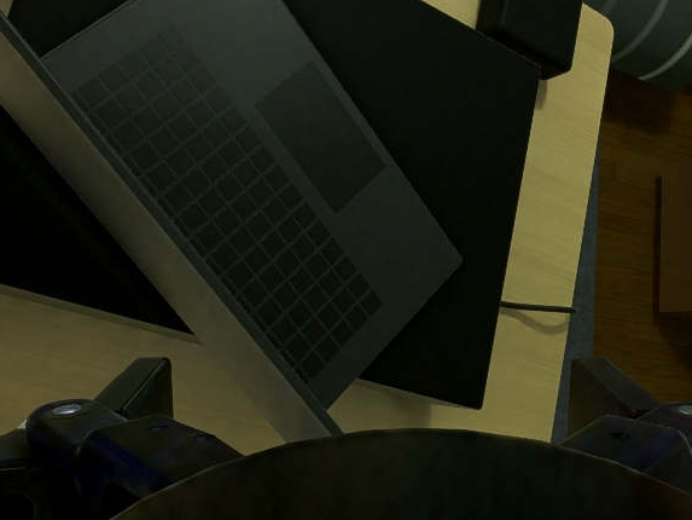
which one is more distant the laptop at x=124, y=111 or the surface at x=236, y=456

the laptop at x=124, y=111

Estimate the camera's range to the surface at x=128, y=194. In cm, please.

I'd estimate 35.6 cm.

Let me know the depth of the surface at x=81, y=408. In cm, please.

Looks like 12.5 cm.

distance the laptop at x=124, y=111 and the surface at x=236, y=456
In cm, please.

Looks like 52.0 cm.

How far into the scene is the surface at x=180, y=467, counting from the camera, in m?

Its depth is about 0.091 m.

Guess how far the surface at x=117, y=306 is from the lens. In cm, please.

The surface at x=117, y=306 sits about 57.4 cm away.

